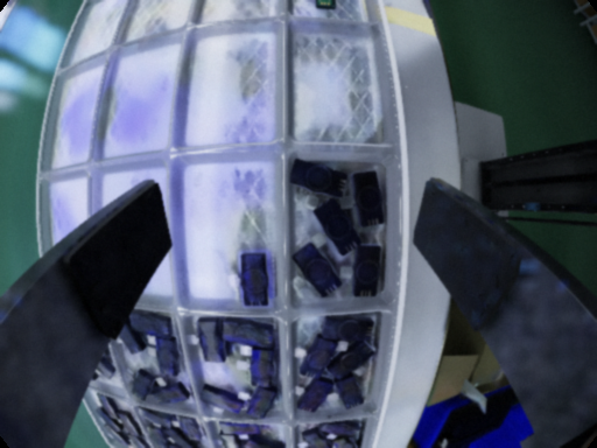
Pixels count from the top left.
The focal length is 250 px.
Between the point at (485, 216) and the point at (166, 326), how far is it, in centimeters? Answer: Roughly 18.2 cm in a straight line.
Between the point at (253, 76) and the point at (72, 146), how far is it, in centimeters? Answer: Roughly 15.9 cm in a straight line.
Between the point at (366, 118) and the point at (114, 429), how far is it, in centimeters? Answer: Roughly 37.4 cm in a straight line.
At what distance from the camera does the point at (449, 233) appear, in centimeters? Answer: Roughly 6.2 cm from the viewpoint.
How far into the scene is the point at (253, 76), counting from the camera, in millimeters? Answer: Maybe 146 mm.
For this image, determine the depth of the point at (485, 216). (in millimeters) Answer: It's about 49 mm away.
